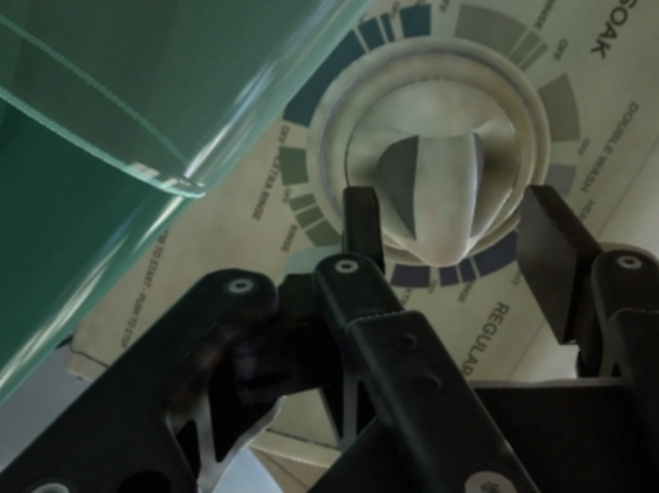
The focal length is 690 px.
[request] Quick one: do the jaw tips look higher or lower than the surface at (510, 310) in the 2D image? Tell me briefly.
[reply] The jaw tips are higher in the 2D image.
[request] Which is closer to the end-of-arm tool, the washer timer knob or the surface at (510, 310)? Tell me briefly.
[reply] the washer timer knob
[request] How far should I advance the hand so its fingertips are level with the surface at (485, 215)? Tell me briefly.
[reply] 29 mm along the approach axis.
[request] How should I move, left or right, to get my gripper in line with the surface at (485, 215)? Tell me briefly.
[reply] For the surface at (485, 215), it's right.
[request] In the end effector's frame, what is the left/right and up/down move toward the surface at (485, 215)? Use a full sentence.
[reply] The gripper should go 18 mm to the right and 13 mm down.
